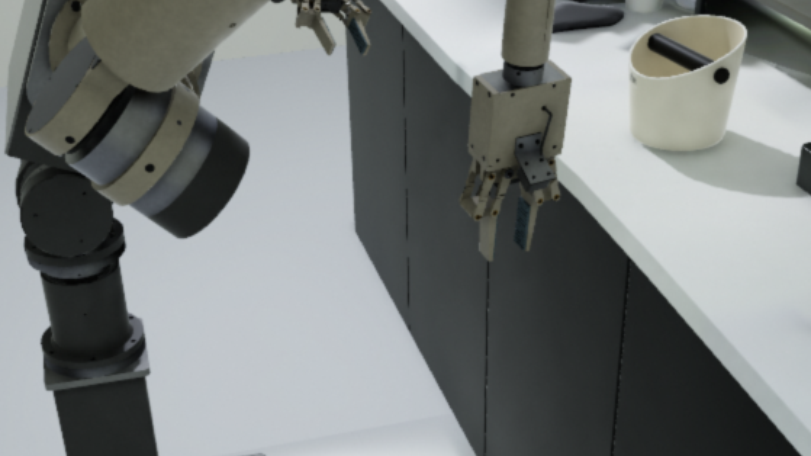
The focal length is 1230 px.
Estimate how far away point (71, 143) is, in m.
1.010
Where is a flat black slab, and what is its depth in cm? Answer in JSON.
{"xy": [599, 18], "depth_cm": 213.2}
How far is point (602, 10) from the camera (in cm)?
216.1
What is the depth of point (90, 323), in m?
1.573
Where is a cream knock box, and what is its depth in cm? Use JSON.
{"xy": [704, 74], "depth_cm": 160.2}
